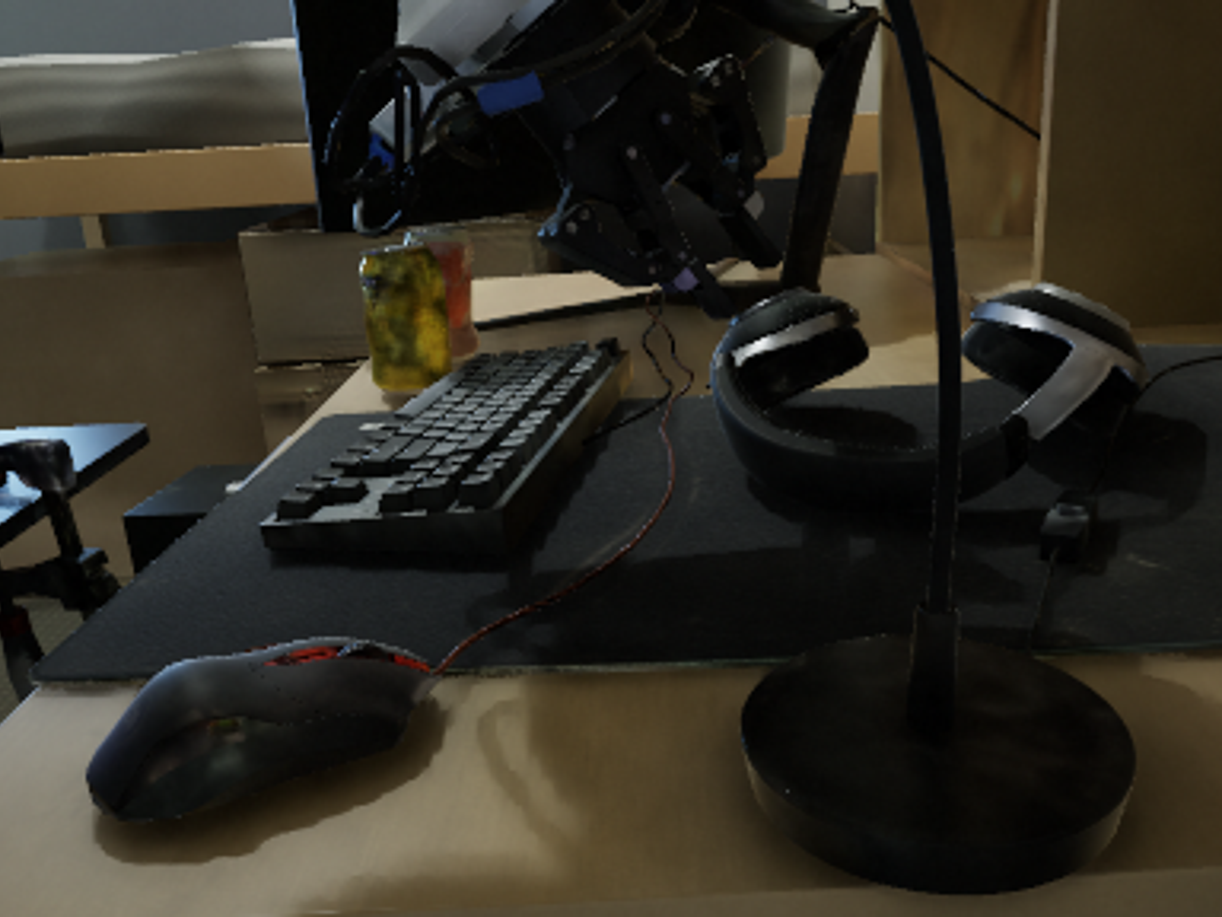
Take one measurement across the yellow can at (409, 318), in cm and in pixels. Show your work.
Actual size ≈ 6.7 cm
Edge pixels: (366, 324), (448, 314)
Apparent size = √((448 - 366)² + (324 - 314)²) = 83 px
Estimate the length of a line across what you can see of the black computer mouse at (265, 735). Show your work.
Actual size ≈ 4.8 cm
Edge pixels: (240, 656), (280, 782)
Apparent size = √((280 - 240)² + (782 - 656)²) = 132 px
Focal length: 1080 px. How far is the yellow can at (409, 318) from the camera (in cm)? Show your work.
Distance from the camera = focal length × actual size / apparent size = 1080 × 6.7 / 83 = 87.2 cm
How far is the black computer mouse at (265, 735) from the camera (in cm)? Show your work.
Distance from the camera = focal length × actual size / apparent size = 1080 × 4.8 / 132 = 39.3 cm
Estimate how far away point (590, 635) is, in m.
0.46
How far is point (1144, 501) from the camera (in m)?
0.55
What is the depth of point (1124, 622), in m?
0.43
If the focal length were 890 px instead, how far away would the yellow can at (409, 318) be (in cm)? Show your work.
Distance from the camera = focal length × actual size / apparent size = 890 × 6.7 / 83 = 71.8 cm
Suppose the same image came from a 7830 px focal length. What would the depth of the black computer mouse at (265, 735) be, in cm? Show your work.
Distance from the camera = focal length × actual size / apparent size = 7830 × 4.8 / 132 = 284.7 cm
